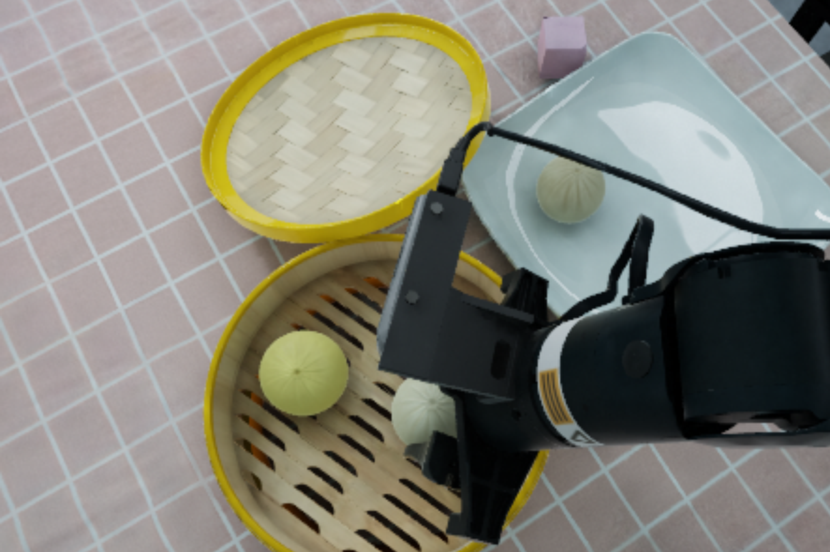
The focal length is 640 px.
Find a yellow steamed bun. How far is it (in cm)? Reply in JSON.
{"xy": [295, 386], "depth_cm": 40.4}
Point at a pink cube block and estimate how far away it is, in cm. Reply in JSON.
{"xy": [568, 51], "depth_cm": 52.1}
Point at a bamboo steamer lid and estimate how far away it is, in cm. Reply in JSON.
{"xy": [317, 148], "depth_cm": 50.0}
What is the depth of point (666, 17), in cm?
57.4
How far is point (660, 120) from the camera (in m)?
0.533
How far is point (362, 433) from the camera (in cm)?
43.1
